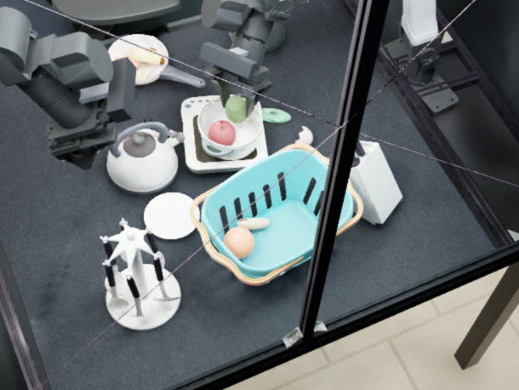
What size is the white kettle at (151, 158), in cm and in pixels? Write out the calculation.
True size ~ 13.0 cm
Edge pixels: (109, 149), (177, 165)
Size in pixels = sqrt((177 - 109)**2 + (165 - 149)**2) = 70 px
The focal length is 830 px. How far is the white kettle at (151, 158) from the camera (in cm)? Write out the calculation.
Distance from the camera = focal length * true size / size in pixels = 830 * 13.0 / 70 = 154.1 cm
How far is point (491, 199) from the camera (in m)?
1.638
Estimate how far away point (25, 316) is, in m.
1.383
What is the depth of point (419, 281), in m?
1.523
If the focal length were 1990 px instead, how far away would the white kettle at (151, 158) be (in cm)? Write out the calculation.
Distance from the camera = focal length * true size / size in pixels = 1990 * 13.0 / 70 = 369.6 cm
